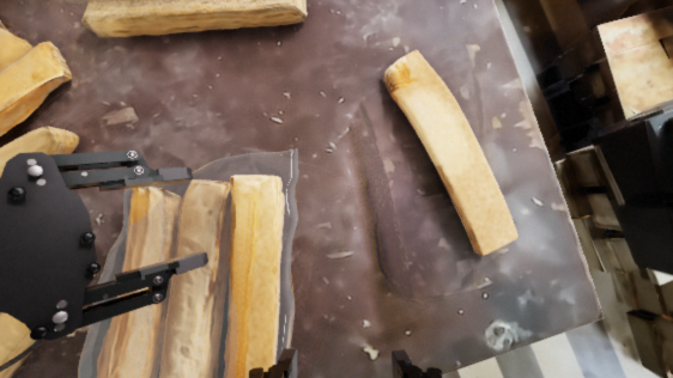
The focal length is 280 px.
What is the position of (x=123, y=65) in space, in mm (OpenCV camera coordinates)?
(-194, -113, 259)

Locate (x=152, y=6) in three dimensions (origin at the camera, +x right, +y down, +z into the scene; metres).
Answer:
(-0.154, -0.153, 0.237)

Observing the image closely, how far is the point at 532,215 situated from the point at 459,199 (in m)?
0.077

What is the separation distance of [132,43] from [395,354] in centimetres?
33.4

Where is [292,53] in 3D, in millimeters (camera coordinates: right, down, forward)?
(-40, -126, 260)

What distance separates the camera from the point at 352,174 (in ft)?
0.844

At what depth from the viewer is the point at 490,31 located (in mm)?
262

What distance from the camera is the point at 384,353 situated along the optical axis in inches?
9.96

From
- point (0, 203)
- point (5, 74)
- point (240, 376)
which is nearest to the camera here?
point (0, 203)

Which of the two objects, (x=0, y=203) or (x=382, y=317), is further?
(x=382, y=317)

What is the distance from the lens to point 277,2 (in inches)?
9.37

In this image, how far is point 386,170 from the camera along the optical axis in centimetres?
25.8

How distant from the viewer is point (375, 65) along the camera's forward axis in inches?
10.25

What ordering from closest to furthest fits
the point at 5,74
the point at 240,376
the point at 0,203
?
the point at 0,203
the point at 240,376
the point at 5,74

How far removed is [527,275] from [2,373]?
0.452 metres

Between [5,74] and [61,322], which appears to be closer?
[61,322]

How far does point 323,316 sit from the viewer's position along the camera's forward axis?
0.254 meters

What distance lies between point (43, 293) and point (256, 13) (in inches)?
9.31

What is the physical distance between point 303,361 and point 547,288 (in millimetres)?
227

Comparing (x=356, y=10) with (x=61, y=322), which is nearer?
(x=61, y=322)

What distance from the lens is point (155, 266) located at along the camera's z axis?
169 mm

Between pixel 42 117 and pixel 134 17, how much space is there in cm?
12.6

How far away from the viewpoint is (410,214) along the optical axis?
0.841 ft
